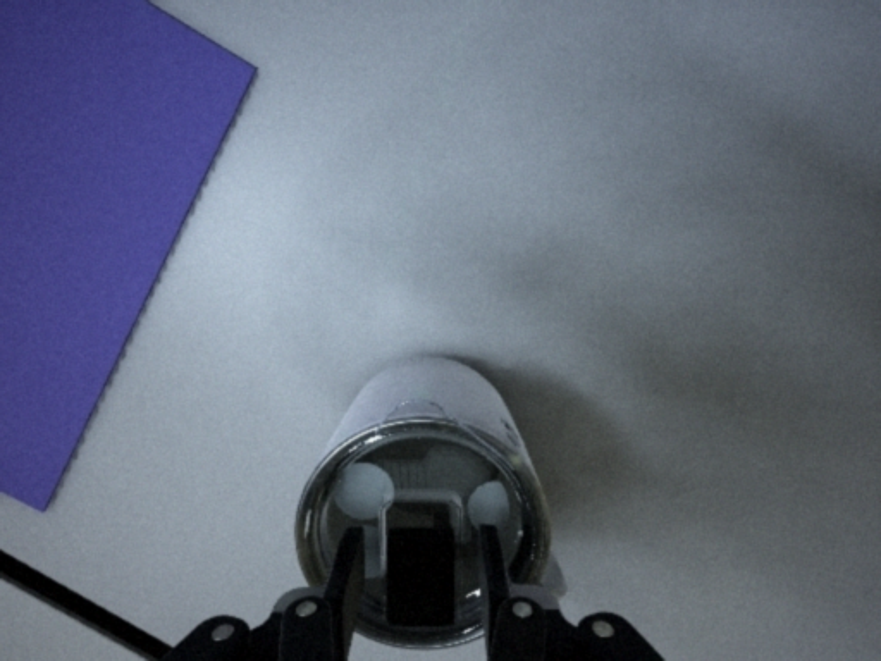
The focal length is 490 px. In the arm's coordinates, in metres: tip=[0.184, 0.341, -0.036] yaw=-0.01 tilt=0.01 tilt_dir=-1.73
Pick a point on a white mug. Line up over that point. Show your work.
White mug: pixel (393, 383)
Spot straight below the gripper: (422, 533)
Gap right in the picture ≈ -0.012 m
Gap up in the picture ≈ 0.046 m
Picture right, in the arm's axes = (cos(yaw), sin(yaw)) = (cos(-0.01), sin(-0.01)) = (1.000, -0.010)
Picture up, in the arm's axes = (-sin(yaw), cos(yaw)) = (0.010, 1.000)
Move = gap right · picture right + gap up · picture up = -0.012 · (1.000, -0.010) + 0.046 · (0.010, 1.000) = (-0.012, 0.046) m
Target = tip + move = (0.184, 0.341) + (-0.012, 0.046) = (0.172, 0.387) m
Distance to move = √((-0.012)² + 0.046²) = 0.048 m
Lined up already (within 0.02 m)? 0.048 ≥ 0.02, so no
